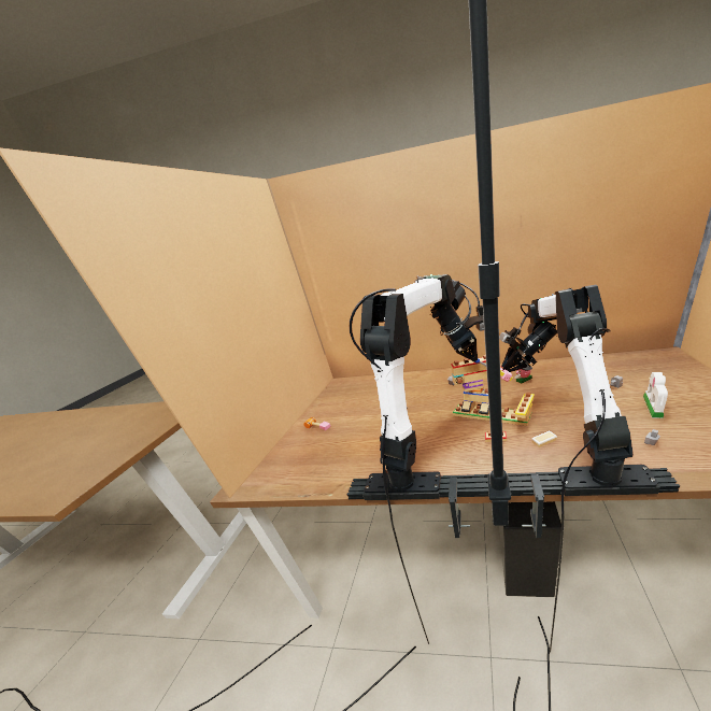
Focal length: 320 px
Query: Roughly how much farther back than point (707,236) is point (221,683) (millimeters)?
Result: roughly 171 mm
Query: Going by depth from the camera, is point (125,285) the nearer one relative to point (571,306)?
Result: no
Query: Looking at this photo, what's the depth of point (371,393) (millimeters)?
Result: roughly 1395 mm
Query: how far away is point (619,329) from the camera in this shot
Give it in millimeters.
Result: roughly 1131 mm
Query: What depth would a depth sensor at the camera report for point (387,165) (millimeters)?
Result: roughly 1256 mm
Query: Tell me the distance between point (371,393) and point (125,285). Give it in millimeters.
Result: roughly 828 mm
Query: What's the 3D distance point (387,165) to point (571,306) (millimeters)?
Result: roughly 842 mm
